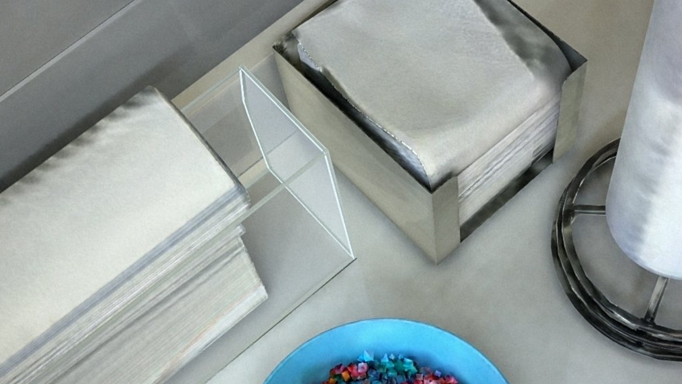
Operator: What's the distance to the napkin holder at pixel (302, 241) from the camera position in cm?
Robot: 65.6
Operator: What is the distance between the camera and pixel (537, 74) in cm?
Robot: 65.9
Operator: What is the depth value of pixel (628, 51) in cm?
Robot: 78.5
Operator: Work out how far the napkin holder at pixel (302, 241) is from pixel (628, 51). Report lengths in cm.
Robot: 31.0
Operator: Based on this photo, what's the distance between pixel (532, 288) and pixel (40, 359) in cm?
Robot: 33.3
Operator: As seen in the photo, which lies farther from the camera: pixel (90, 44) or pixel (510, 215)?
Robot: pixel (510, 215)
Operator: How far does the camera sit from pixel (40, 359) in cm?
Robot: 55.3
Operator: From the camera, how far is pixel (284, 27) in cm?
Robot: 70.8
